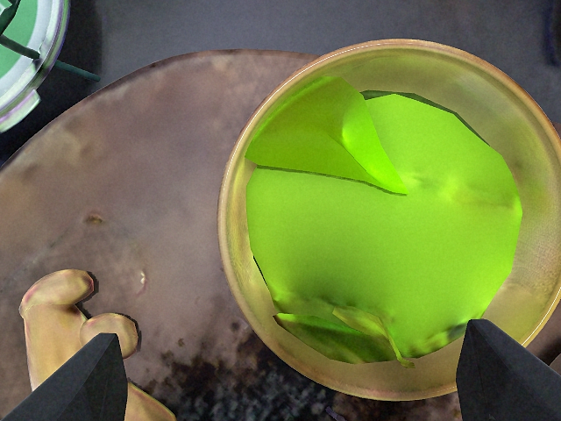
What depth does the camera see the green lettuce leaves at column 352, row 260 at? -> 20.4 centimetres.
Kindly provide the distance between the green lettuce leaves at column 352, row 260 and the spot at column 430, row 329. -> 3.7 centimetres.
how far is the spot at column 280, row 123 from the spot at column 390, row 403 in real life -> 12.8 centimetres.
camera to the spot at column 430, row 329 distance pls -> 20.7 centimetres.
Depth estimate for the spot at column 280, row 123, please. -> 19.7 centimetres.
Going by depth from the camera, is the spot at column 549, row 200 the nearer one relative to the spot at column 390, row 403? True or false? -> True.
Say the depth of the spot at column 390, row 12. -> 32.5 centimetres.
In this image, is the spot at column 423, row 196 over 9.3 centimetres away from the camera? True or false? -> True.
